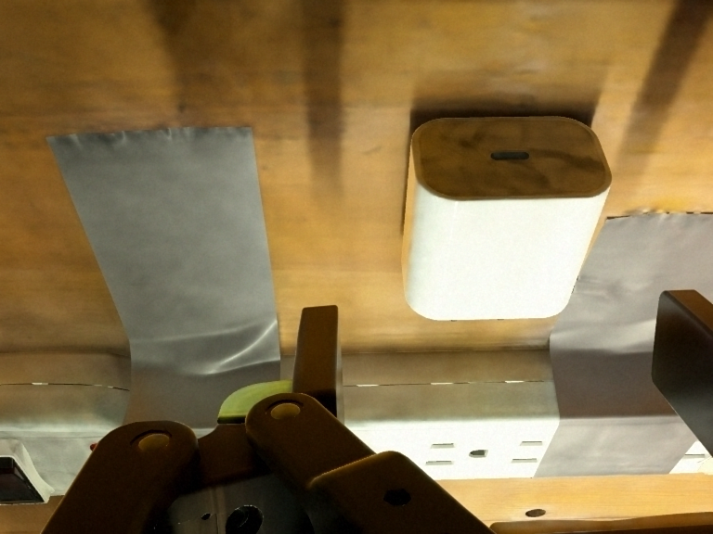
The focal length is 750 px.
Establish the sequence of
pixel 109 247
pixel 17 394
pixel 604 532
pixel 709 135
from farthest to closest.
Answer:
pixel 17 394 > pixel 109 247 > pixel 709 135 > pixel 604 532

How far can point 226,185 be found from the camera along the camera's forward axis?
0.186m

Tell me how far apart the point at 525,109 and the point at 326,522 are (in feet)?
0.373

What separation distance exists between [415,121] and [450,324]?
8.2 centimetres

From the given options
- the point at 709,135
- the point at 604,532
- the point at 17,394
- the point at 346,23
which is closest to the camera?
the point at 604,532

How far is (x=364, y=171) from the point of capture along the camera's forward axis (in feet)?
0.603

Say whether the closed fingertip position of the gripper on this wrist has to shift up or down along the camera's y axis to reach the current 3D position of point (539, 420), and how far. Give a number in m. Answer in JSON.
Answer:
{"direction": "down", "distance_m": 0.034}

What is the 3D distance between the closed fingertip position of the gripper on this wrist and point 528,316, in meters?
0.026

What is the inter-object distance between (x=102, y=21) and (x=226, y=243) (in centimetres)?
6.9

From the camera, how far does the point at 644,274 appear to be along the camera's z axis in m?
0.218

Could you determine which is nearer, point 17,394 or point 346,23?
point 346,23

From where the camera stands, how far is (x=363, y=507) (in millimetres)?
82

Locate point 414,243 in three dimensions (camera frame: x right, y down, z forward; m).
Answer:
(0.013, -0.005, 0.170)

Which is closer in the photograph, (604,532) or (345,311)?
(604,532)

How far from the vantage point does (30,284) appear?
213 mm

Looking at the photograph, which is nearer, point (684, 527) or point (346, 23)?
point (684, 527)

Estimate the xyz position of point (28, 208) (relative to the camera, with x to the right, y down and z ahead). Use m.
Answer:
(-0.083, -0.015, 0.190)

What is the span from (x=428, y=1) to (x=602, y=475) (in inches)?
7.08

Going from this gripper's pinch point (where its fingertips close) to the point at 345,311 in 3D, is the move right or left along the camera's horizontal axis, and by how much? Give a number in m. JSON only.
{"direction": "left", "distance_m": 0.033}

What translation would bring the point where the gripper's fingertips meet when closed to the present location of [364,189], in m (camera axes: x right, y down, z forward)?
(-0.027, -0.032, 0.026)

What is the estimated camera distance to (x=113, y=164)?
0.588ft

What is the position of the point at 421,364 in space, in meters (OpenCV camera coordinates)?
(0.021, 0.031, 0.239)

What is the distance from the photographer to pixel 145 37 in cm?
15.4

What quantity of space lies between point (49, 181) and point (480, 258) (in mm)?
105

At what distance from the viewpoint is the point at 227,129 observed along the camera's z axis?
6.77 inches

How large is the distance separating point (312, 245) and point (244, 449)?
0.326 feet

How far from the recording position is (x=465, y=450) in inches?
9.45
